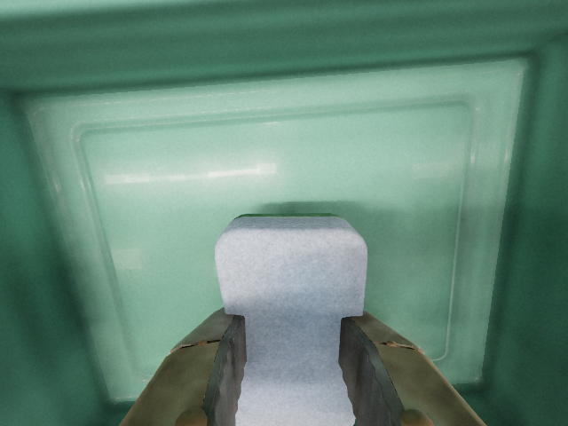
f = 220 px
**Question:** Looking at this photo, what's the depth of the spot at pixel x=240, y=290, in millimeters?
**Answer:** roughly 97 millimetres

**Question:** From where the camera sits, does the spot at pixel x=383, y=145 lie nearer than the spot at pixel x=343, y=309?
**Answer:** no

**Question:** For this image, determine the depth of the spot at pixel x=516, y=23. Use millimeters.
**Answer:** roughly 98 millimetres

